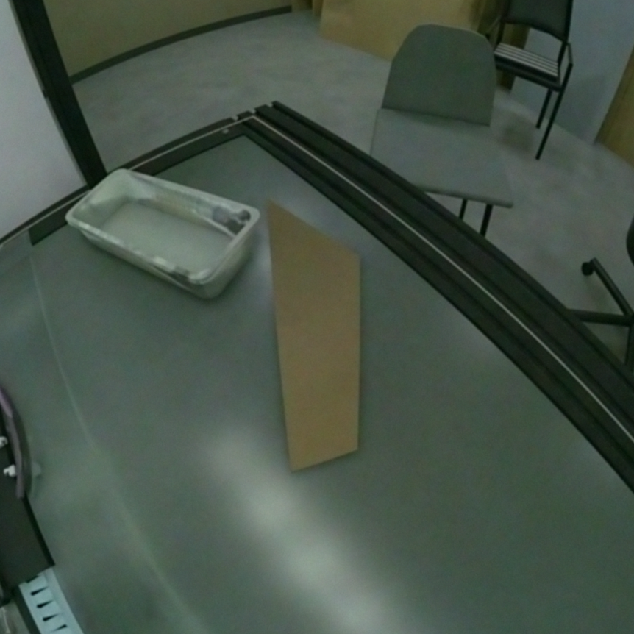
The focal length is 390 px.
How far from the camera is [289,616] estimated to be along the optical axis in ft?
0.64

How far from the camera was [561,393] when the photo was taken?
10.61 inches

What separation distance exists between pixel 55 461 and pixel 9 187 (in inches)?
13.41

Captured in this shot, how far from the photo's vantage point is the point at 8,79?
27.1 cm

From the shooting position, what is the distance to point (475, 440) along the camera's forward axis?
10.17 inches

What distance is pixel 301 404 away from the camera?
10.77 inches

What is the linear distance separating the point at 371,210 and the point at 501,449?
0.837 ft

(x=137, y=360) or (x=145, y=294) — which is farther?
(x=145, y=294)

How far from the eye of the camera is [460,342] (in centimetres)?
30.3

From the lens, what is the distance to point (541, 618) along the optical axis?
0.592ft

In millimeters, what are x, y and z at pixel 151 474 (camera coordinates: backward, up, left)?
(-247, -113, 118)

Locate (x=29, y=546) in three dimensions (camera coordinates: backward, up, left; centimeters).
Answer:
(-19.8, -17.1, 21.2)

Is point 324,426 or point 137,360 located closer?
point 324,426

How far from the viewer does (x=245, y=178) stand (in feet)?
1.39

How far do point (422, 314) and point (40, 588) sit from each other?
38.0 cm

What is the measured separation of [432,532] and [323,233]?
276 millimetres

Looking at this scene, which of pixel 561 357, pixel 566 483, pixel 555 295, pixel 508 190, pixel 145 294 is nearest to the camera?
pixel 566 483
